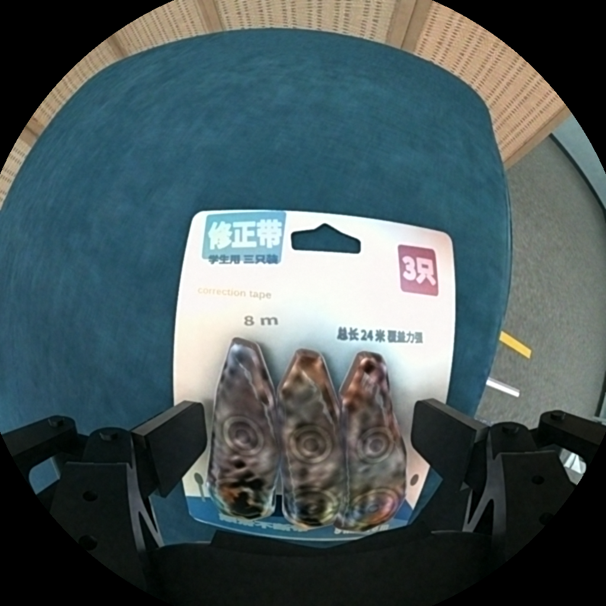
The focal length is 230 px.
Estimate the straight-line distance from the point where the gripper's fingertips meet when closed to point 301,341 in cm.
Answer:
3.5

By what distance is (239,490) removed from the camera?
67 millimetres

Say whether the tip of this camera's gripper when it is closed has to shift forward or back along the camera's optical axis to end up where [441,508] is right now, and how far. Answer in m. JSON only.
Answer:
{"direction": "forward", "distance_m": 0.040}

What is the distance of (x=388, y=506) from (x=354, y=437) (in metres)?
0.045

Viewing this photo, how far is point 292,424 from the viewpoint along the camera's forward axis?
71mm

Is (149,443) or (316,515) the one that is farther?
(316,515)

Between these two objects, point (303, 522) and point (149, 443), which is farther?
point (303, 522)

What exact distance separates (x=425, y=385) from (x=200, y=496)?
0.408 feet

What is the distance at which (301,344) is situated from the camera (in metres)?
0.087

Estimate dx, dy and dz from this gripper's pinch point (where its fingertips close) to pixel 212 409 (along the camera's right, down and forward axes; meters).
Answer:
(-0.042, -0.004, 0.001)

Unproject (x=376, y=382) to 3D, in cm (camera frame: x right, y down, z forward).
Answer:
(2.5, 2.7, 7.2)

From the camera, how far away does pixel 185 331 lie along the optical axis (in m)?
0.087

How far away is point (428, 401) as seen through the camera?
0.072 metres

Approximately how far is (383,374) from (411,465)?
59 millimetres

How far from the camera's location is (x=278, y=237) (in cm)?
9.1

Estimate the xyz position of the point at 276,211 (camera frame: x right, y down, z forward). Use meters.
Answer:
(-0.012, -0.040, 0.093)

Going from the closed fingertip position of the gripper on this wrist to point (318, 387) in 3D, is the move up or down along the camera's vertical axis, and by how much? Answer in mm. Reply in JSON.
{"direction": "up", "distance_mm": 22}

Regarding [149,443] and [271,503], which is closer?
[149,443]

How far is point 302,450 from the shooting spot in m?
0.069

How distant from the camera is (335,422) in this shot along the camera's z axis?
7.2 centimetres

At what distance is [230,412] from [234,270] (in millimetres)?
55

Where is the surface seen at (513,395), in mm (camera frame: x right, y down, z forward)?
(1124, 492, 768)

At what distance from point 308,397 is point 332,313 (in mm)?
34

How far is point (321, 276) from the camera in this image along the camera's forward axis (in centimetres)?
9.0

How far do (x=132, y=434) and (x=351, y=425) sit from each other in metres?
0.070
